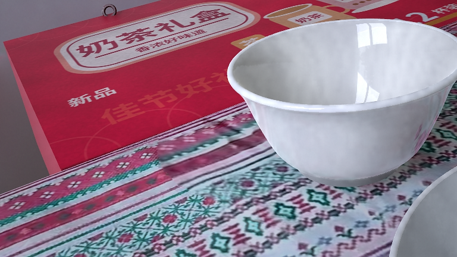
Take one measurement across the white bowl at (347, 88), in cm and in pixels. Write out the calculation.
True span: about 8.4 cm
Edge pixels: (245, 102), (444, 102)
Apparent span = 444 - 245 = 199 px
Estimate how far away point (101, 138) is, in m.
0.344
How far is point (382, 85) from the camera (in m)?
0.287
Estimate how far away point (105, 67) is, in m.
0.462
